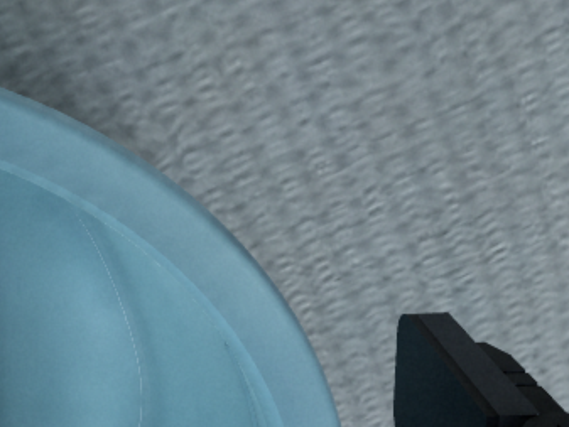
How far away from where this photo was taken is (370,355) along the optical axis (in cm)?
33.9

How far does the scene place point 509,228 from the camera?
0.33 m

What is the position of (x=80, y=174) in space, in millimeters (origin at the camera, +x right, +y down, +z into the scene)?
(-42, -8, 190)

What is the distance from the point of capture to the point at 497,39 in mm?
302

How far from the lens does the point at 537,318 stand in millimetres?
347

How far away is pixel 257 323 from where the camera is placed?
213 millimetres

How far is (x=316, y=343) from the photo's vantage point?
33.2 cm

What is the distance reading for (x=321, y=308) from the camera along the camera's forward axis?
12.89 inches

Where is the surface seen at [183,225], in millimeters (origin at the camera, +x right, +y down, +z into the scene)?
(-22, 3, 199)

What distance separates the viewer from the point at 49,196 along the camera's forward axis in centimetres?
28.6

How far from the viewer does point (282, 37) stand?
28.6 cm

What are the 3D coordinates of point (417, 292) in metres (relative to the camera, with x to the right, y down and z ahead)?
(0.045, 0.027, 0.333)
